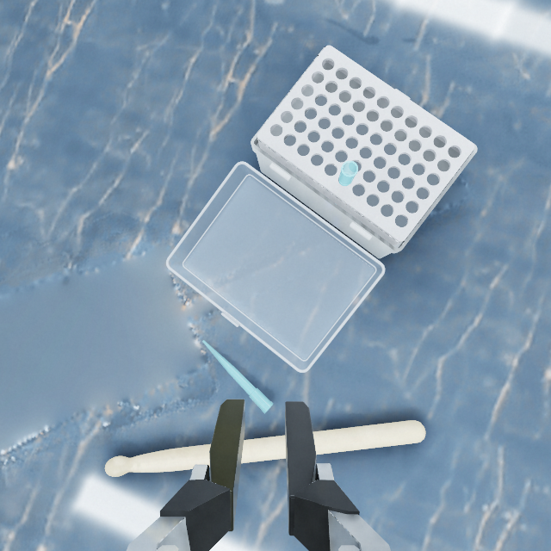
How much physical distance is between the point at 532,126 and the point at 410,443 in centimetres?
25.2

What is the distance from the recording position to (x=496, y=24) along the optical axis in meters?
0.288

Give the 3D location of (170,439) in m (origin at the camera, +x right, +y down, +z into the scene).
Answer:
(-0.078, 0.122, 0.276)

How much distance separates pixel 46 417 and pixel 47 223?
15.0 centimetres

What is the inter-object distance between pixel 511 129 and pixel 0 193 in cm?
40.2

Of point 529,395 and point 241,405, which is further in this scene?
point 529,395

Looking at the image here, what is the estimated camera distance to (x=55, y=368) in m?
0.285

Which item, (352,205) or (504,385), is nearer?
(352,205)

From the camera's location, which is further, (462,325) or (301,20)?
(301,20)

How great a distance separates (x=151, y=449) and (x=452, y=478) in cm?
21.8

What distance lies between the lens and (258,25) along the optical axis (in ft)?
0.980

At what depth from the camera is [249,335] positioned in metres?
0.279

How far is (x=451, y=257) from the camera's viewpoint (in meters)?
0.276

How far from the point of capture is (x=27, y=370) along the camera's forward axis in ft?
0.939

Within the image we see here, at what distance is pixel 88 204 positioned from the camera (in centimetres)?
29.4

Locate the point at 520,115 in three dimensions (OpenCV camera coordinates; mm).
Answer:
(185, -121, 282)

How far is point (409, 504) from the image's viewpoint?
26.4 cm
